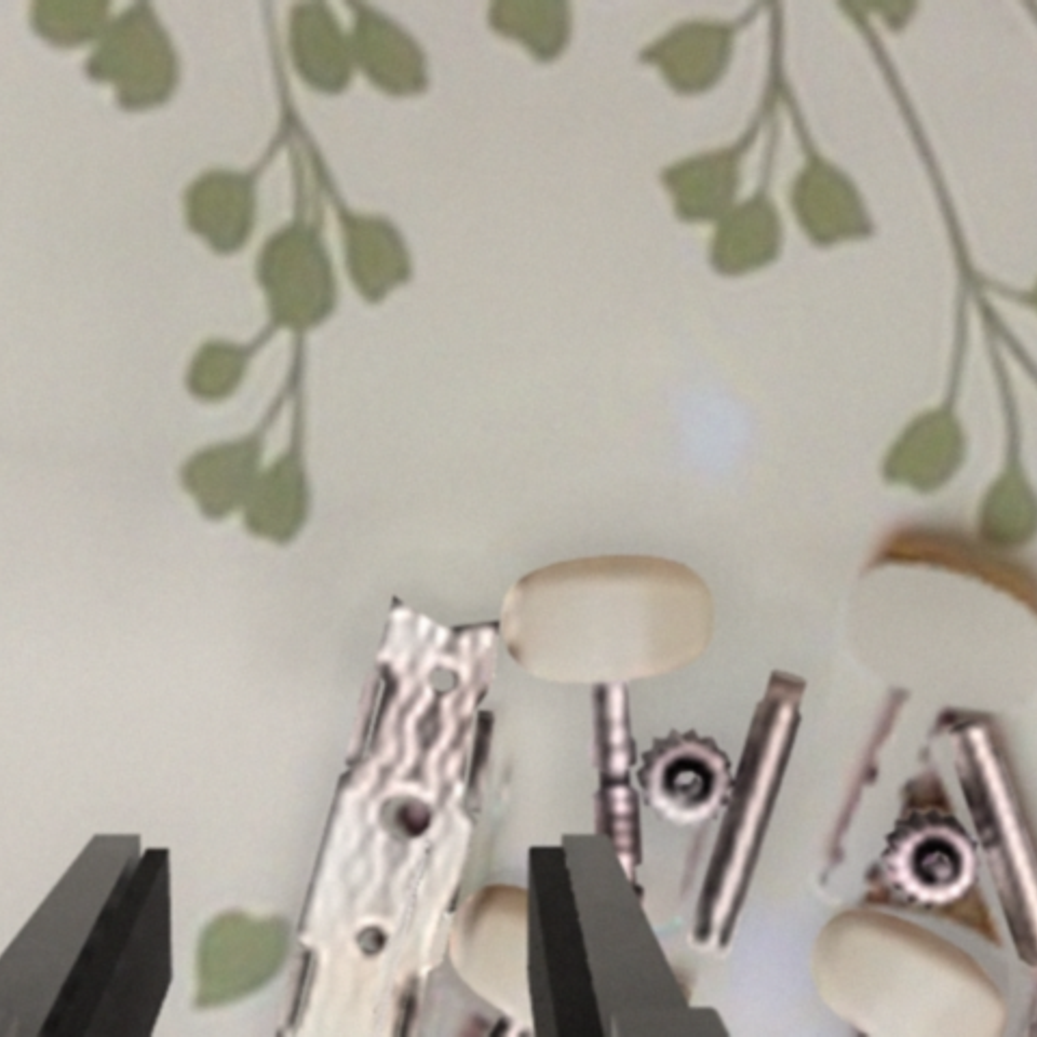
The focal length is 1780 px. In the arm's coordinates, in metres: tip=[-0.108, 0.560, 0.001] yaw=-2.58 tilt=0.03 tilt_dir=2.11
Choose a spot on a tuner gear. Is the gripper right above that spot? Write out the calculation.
Tuner gear: pixel (955, 873)
Going straight down, the gripper lands at: (369, 759)
Error right in the picture ≈ 0.066 m
Error up in the picture ≈ -0.013 m
Picture right, in the arm's axes = (cos(yaw), sin(yaw)) = (cos(-2.58), sin(-2.58)) = (-0.846, -0.533)
Picture up, in the arm's axes = (-sin(yaw), cos(yaw)) = (0.533, -0.846)
Move = error right × picture right + error up × picture up = 0.066 × (-0.846, -0.533) + (-0.013) × (0.533, -0.846) = (-0.063, -0.024) m
New position = tip + move = (-0.108, 0.560) + (-0.063, -0.024) = (-0.171, 0.536) m
Distance to move = √((-0.063)² + (-0.024)²) = 0.067 m
Lined up (within 0.02 m)? 0.067 ≥ 0.02, so no
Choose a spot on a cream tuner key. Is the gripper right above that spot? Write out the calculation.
Cream tuner key: pixel (636, 631)
Going straight down, the gripper lands at: (369, 759)
Error right in the picture ≈ 0.029 m
Error up in the picture ≈ 0.016 m
Picture right, in the arm's axes = (cos(yaw), sin(yaw)) = (cos(-2.58), sin(-2.58)) = (-0.846, -0.533)
Picture up, in the arm's axes = (-sin(yaw), cos(yaw)) = (0.533, -0.846)
Move = error right × picture right + error up × picture up = 0.029 × (-0.846, -0.533) + 0.016 × (0.533, -0.846) = (-0.016, -0.029) m
New position = tip + move = (-0.108, 0.560) + (-0.016, -0.029) = (-0.124, 0.531) m
Distance to move = √((-0.016)² + (-0.029)²) = 0.033 m
Lined up (within 0.02 m)? 0.033 ≥ 0.02, so no
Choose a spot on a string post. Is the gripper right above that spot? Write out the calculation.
String post: pixel (726, 858)
Going straight down, the gripper lands at: (369, 759)
Error right in the picture ≈ 0.040 m
Error up in the picture ≈ -0.011 m
Picture right, in the arm's axes = (cos(yaw), sin(yaw)) = (cos(-2.58), sin(-2.58)) = (-0.846, -0.533)
Picture up, in the arm's axes = (-sin(yaw), cos(yaw)) = (0.533, -0.846)
Move = error right × picture right + error up × picture up = 0.040 × (-0.846, -0.533) + (-0.011) × (0.533, -0.846) = (-0.040, -0.012) m
New position = tip + move = (-0.108, 0.560) + (-0.040, -0.012) = (-0.148, 0.548) m
Distance to move = √((-0.040)² + (-0.012)²) = 0.042 m
Lined up (within 0.02 m)? 0.042 ≥ 0.02, so no
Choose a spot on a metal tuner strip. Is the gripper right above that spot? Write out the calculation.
Metal tuner strip: pixel (355, 992)
Going straight down, the gripper lands at: (369, 759)
Error right in the picture ≈ -0.002 m
Error up in the picture ≈ -0.028 m
Picture right, in the arm's axes = (cos(yaw), sin(yaw)) = (cos(-2.58), sin(-2.58)) = (-0.846, -0.533)
Picture up, in the arm's axes = (-sin(yaw), cos(yaw)) = (0.533, -0.846)
Move = error right × picture right + error up × picture up = -0.002 × (-0.846, -0.533) + (-0.028) × (0.533, -0.846) = (-0.013, 0.025) m
New position = tip + move = (-0.108, 0.560) + (-0.013, 0.025) = (-0.121, 0.585) m
Distance to move = √((-0.013)² + 0.025²) = 0.028 m
Lined up (within 0.02 m)? 0.028 ≥ 0.02, so no
